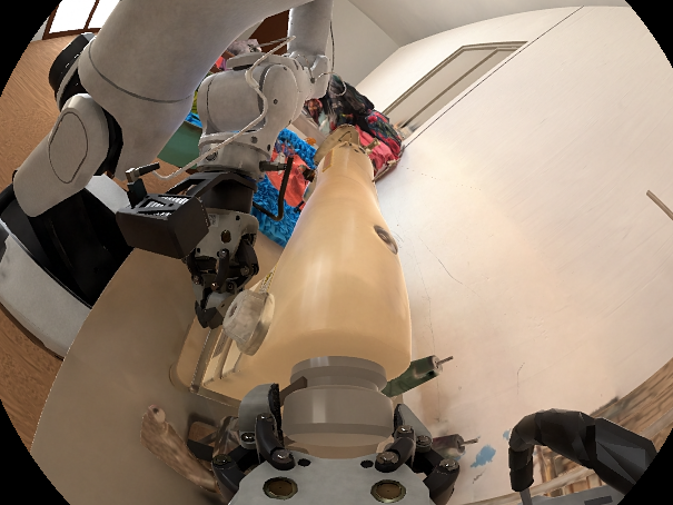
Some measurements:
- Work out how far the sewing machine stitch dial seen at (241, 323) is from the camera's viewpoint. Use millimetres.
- Measured from the camera, the sewing machine stitch dial seen at (241, 323) is 175 millimeters away.
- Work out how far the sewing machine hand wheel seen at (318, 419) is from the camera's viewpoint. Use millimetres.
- Measured from the camera, the sewing machine hand wheel seen at (318, 419) is 120 millimeters away.
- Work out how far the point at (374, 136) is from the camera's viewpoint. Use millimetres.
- Measured from the camera, the point at (374, 136) is 1159 millimeters away.
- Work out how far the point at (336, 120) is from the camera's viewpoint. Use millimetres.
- Measured from the camera, the point at (336, 120) is 1098 millimeters away.
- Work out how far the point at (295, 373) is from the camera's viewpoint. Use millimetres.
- Measured from the camera, the point at (295, 373) is 157 millimeters away.
